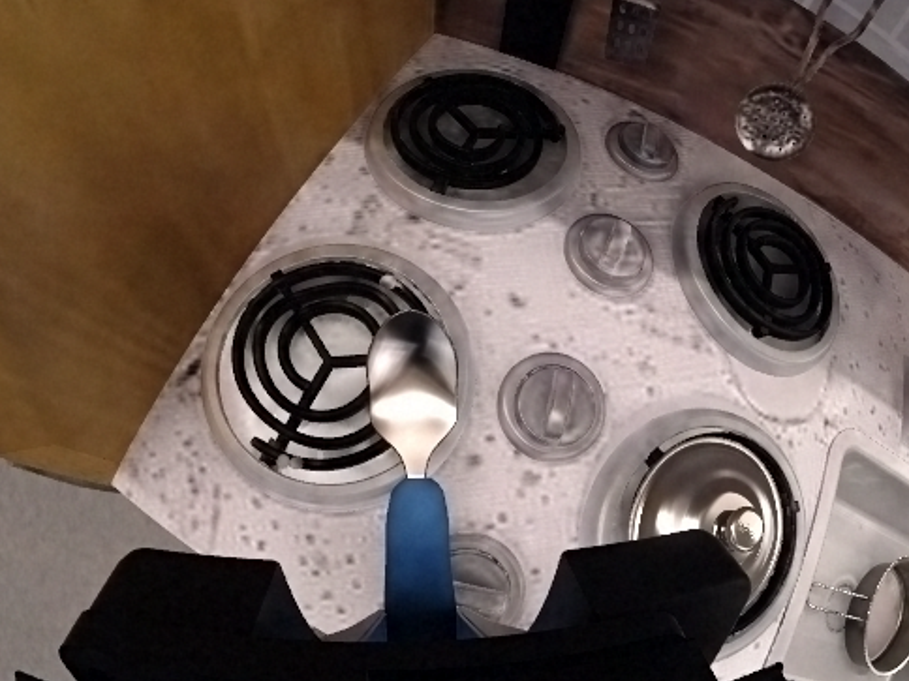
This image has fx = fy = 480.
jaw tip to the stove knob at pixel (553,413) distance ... 4.1 in.
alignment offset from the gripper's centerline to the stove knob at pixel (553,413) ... 2.4 in right, then 1.4 in up.
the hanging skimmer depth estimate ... 7.5 in.
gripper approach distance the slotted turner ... 5.3 in.
